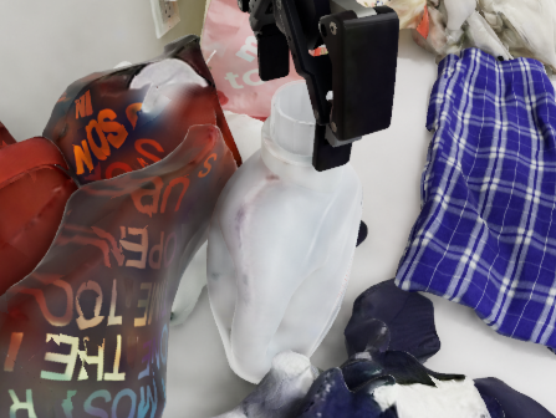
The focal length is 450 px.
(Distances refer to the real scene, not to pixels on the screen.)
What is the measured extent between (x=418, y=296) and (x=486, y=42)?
1.660 feet

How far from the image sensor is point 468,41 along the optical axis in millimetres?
771

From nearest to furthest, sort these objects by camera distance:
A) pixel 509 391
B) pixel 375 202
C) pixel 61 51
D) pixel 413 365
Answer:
1. pixel 413 365
2. pixel 509 391
3. pixel 61 51
4. pixel 375 202

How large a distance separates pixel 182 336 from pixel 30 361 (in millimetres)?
265

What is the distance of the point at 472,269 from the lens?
19.56 inches

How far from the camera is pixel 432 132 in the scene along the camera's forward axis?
69.2cm

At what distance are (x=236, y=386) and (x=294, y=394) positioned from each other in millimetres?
121

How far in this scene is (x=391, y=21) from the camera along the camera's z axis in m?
0.165

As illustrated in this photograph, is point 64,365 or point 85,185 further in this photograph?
point 85,185

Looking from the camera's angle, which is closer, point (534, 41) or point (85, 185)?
point (85, 185)

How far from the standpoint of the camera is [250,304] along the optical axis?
0.951 ft

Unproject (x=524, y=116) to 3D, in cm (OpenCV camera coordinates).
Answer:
(43.1, -14.0, 68.6)

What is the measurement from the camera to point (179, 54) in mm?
404

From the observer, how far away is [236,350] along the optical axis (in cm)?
34.1

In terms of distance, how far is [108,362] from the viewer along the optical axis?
0.846 ft

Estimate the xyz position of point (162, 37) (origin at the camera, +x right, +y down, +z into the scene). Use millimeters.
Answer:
(-189, -290, 700)

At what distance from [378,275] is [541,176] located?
0.303 meters
